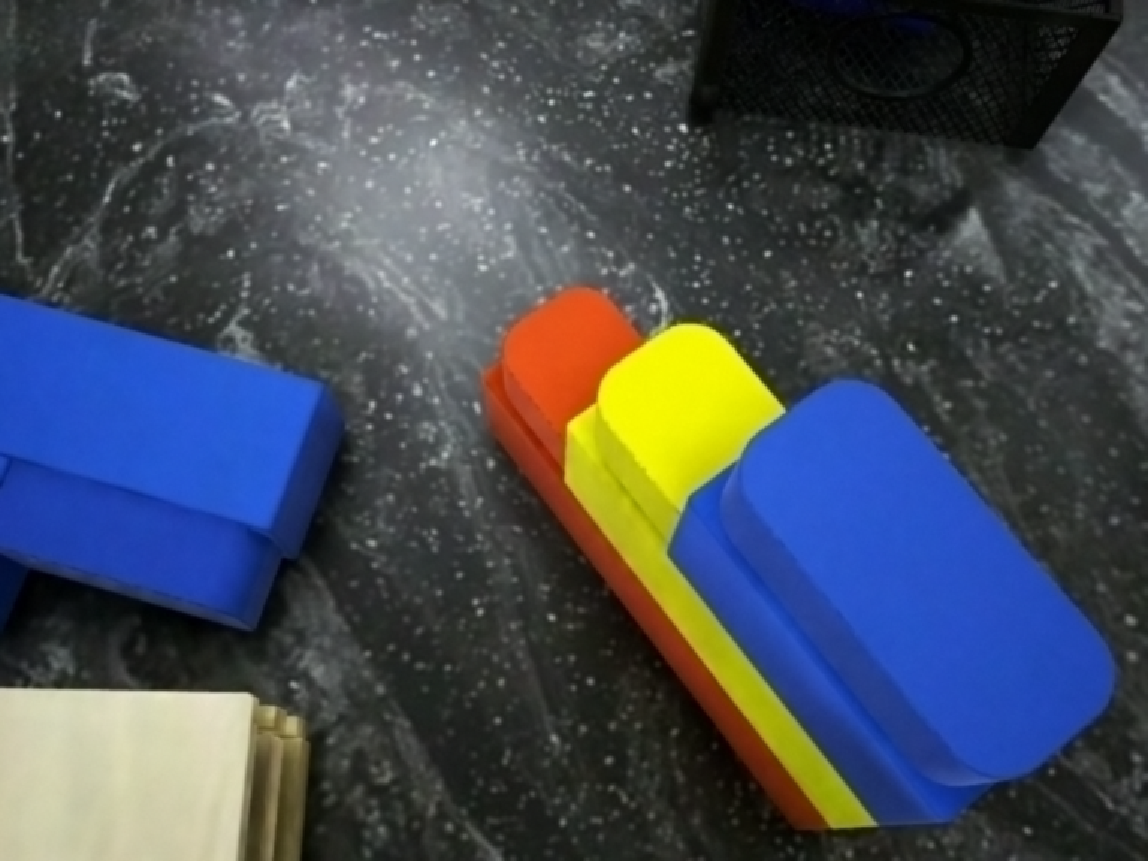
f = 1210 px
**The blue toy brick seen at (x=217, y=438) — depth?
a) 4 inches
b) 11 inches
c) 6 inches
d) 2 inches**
b) 11 inches

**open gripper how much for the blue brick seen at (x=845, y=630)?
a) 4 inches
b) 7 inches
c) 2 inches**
c) 2 inches

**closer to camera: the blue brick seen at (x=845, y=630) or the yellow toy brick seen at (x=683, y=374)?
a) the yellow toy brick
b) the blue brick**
b) the blue brick

